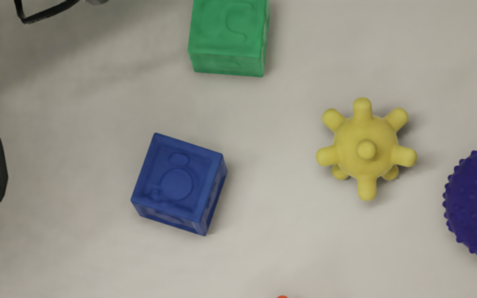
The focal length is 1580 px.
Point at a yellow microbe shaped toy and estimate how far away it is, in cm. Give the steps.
Position in the image: (371, 157)
Endpoints: (331, 170), (403, 109)
Size in pixels = sqrt((403 - 331)^2 + (170 - 109)^2) = 94 px
Real size ≈ 7.1 cm
Depth = focal length * real size / size in pixels = 1580 * 7.1 / 94 = 119.3 cm
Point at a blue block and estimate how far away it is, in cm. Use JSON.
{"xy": [186, 181], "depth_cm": 114.0}
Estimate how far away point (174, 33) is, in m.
1.223
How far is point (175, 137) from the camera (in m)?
1.204
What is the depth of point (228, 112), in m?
1.206
